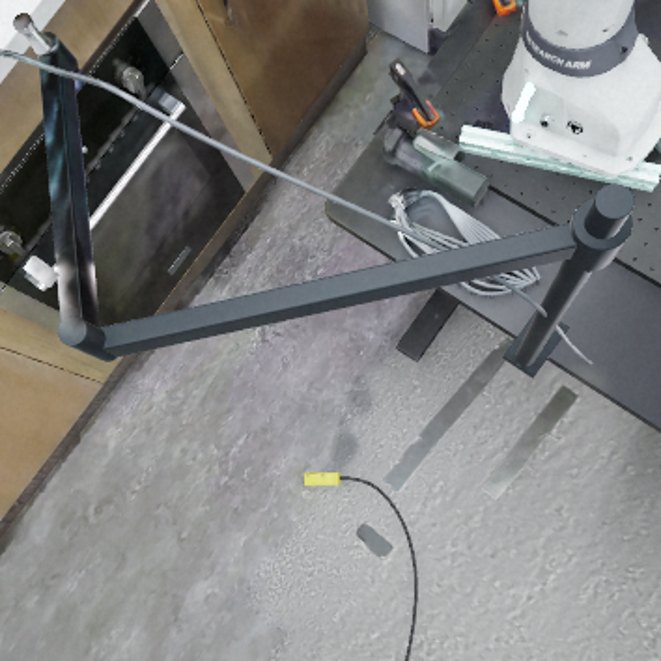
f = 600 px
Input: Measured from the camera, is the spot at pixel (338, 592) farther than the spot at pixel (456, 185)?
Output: yes
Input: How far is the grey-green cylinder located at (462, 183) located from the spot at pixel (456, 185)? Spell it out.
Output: eight millimetres
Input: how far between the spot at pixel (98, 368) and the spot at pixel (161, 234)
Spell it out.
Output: three hundred ninety-nine millimetres
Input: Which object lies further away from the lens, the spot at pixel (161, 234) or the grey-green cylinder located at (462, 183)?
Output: the spot at pixel (161, 234)
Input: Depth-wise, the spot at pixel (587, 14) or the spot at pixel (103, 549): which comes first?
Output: the spot at pixel (587, 14)
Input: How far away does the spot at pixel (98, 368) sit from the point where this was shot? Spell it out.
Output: one thousand five hundred fifty-eight millimetres
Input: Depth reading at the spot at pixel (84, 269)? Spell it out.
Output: five hundred six millimetres
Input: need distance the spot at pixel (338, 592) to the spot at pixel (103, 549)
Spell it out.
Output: six hundred sixty-four millimetres
